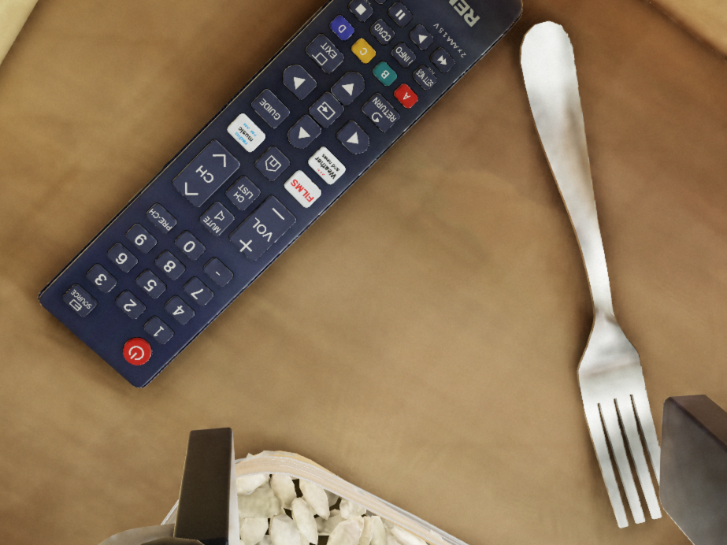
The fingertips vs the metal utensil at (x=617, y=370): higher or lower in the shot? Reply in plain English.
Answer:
The fingertips are lower in the shot.
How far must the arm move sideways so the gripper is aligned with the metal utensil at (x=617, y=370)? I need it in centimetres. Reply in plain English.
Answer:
To line the gripper up with the metal utensil at (x=617, y=370), it needs to move 9.1cm to the right.
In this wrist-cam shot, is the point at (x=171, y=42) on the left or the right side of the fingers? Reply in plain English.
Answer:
The point at (x=171, y=42) is positioned to the gripper's left.
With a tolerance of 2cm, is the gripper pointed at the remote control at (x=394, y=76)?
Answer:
no
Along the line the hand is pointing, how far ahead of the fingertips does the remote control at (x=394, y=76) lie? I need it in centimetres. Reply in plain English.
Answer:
The forward distance from the fingertips along the gripper's axis to the remote control at (x=394, y=76) is 12.1cm.
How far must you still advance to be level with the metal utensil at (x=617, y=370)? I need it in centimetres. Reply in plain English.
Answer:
The remaining forward travel before the fingers are even with the metal utensil at (x=617, y=370) is 14.0cm.
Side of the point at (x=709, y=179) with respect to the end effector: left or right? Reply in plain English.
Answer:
The point at (x=709, y=179) is positioned to the gripper's right.
